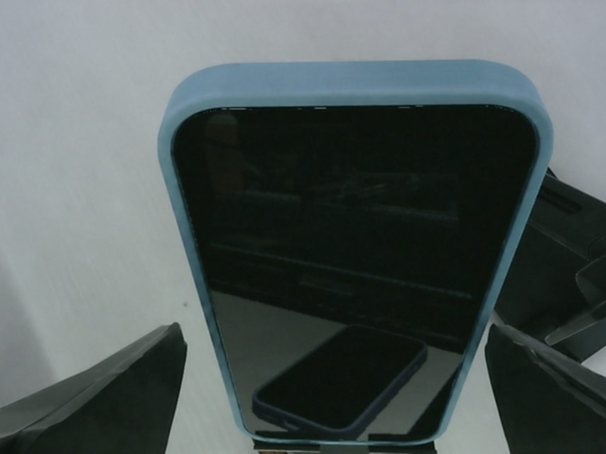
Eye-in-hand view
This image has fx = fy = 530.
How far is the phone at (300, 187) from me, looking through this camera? 10.7 centimeters
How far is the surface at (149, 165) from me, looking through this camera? 29.8 centimeters
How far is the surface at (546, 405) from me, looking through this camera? 10.7 centimeters
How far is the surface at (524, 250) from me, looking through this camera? 27.5 centimeters
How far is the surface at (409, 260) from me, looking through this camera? 12.2 centimeters
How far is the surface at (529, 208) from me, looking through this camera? 10.8 centimeters
